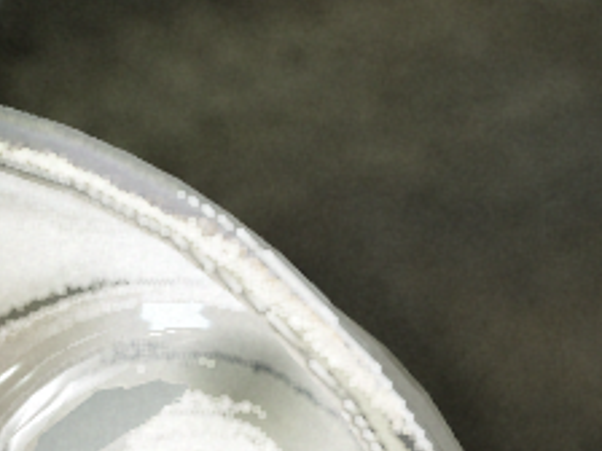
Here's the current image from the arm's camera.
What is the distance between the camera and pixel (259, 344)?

171 mm.

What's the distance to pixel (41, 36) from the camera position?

182 mm.

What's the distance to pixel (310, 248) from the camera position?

172 mm.

